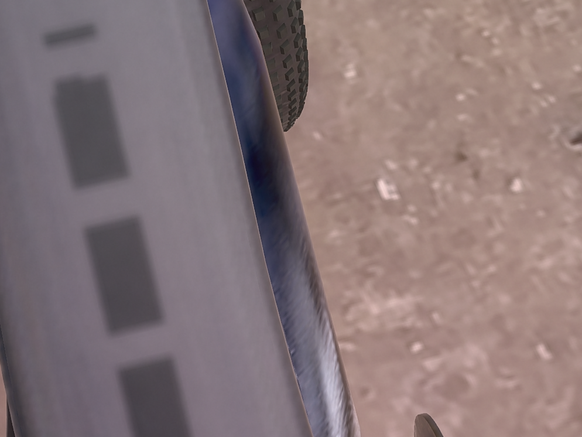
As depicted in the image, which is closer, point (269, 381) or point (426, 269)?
point (269, 381)

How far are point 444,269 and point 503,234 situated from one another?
58 mm

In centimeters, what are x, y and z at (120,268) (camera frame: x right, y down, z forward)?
(-2.3, 0.7, 15.5)

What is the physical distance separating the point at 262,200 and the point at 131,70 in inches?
4.44

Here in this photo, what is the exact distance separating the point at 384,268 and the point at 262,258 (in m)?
0.709

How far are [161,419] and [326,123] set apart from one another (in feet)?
2.612

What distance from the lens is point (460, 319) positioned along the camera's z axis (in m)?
0.845

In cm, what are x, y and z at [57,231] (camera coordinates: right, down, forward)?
(-3.2, 0.2, 15.5)

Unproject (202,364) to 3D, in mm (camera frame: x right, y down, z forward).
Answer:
(-12, 20, 156)

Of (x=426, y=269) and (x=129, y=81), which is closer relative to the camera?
(x=129, y=81)

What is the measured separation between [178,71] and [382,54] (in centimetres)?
83.9

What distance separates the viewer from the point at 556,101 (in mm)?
957

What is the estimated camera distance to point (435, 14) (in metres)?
1.002

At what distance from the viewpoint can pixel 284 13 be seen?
1.898 ft

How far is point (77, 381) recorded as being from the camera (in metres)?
0.155

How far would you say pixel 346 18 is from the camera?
1.002 m

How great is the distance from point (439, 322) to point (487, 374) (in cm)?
5.2

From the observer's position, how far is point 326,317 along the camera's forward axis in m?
0.298

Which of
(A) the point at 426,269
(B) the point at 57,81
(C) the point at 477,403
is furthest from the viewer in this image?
(A) the point at 426,269

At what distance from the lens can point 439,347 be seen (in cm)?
83.2

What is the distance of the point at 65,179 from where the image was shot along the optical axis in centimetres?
15.5

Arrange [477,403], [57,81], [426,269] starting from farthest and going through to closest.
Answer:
[426,269] → [477,403] → [57,81]

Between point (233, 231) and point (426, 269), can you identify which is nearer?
point (233, 231)
